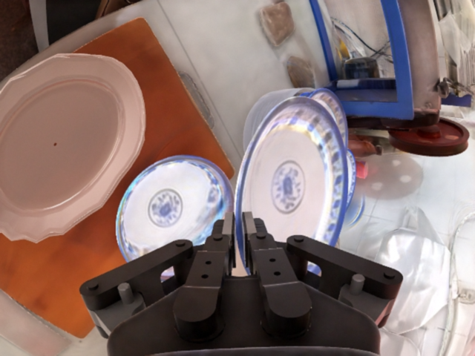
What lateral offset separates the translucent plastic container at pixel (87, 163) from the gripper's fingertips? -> Left: 18.1 cm
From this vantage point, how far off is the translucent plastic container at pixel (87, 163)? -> 24.0 cm
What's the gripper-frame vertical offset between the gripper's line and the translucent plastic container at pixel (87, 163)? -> Up: 3.2 cm
